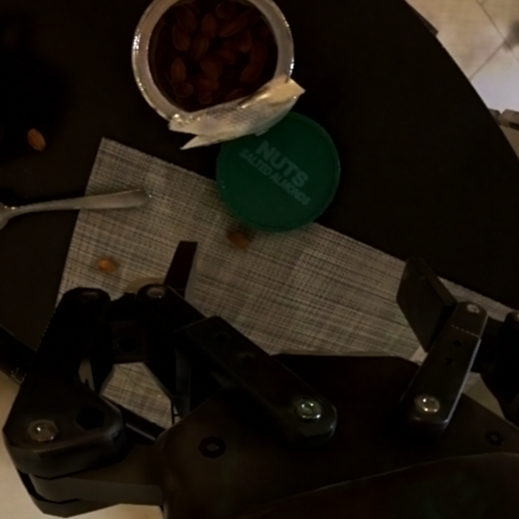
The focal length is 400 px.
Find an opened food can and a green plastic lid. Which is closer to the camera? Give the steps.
Opened food can: pixel (210, 122), depth ≈ 20.8 cm
Green plastic lid: pixel (271, 194), depth ≈ 28.1 cm
Compare the depths: 20.8 < 28.1
Answer: opened food can
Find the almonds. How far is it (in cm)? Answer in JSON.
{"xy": [174, 77], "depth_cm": 22.5}
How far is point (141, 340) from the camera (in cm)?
10.9
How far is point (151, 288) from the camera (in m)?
0.113
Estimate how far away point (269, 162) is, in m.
0.273
